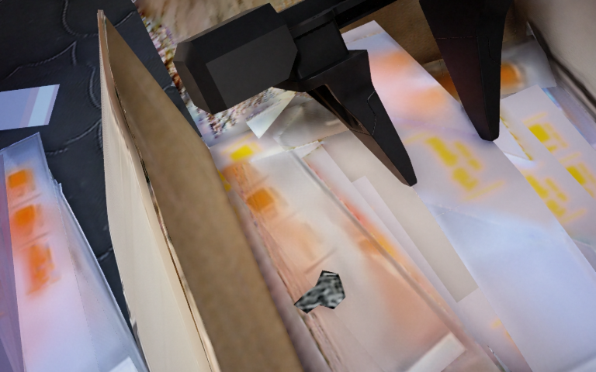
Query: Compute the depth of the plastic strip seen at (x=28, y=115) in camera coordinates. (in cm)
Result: About 56.6 centimetres.
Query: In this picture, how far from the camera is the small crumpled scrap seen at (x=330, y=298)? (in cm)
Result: About 39.6 centimetres.
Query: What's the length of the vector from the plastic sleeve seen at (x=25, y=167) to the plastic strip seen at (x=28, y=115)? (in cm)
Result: About 6.1 centimetres.
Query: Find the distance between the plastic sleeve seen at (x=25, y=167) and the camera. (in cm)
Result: About 52.7 centimetres.
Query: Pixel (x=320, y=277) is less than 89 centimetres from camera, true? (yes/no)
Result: Yes.
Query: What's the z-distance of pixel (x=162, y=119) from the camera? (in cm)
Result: About 37.9 centimetres.
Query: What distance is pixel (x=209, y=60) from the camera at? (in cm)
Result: About 23.6 centimetres.
